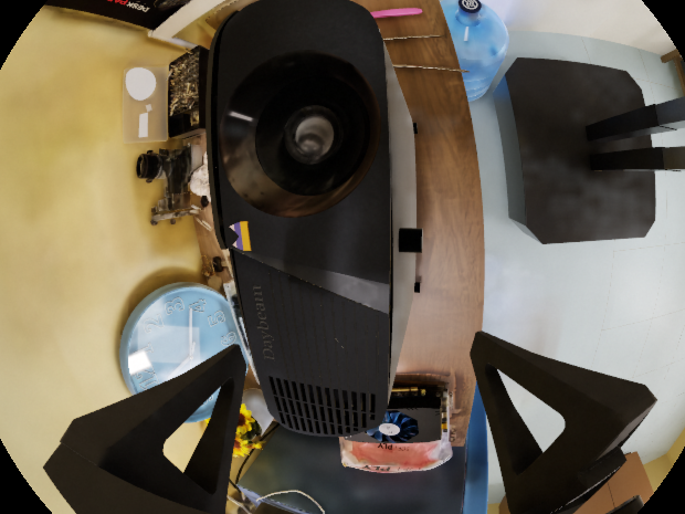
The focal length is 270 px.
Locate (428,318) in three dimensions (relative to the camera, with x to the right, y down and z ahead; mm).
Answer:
(121, 88, 361)

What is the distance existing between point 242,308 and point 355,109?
137 millimetres

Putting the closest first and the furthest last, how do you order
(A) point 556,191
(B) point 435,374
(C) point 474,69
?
1. (B) point 435,374
2. (C) point 474,69
3. (A) point 556,191

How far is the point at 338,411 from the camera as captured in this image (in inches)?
7.98

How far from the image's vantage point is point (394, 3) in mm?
252

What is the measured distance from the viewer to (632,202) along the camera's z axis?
1.696 feet

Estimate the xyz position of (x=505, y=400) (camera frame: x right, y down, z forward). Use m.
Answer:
(0.063, 0.056, 0.081)

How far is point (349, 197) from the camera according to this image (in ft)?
0.400

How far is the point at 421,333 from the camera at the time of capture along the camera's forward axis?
37.0cm

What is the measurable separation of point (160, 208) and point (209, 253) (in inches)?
5.06

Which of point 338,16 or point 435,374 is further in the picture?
point 435,374

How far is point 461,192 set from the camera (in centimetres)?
30.4

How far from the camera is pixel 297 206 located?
137 mm

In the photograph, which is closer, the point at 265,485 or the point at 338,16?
the point at 338,16

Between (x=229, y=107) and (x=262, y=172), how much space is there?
44 millimetres

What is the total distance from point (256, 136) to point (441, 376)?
407 mm

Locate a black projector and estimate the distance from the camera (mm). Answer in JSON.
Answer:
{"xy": [332, 313], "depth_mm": 143}

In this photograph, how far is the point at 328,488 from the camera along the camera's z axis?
1.238 feet
